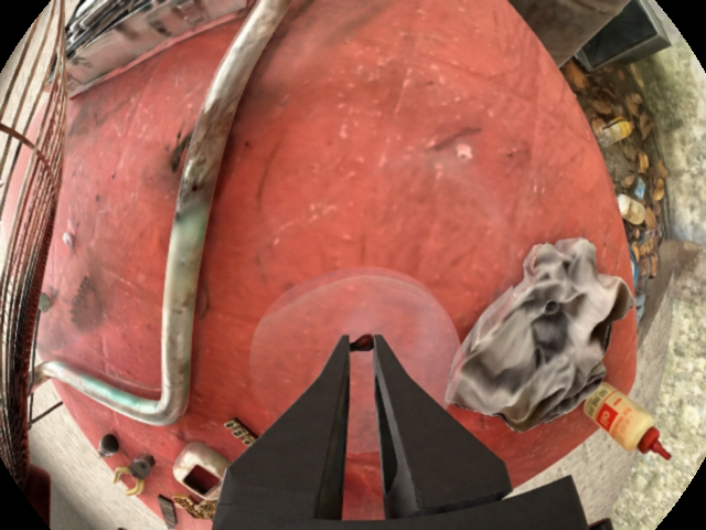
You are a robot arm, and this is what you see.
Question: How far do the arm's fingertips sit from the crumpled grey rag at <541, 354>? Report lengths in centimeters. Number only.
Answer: 14

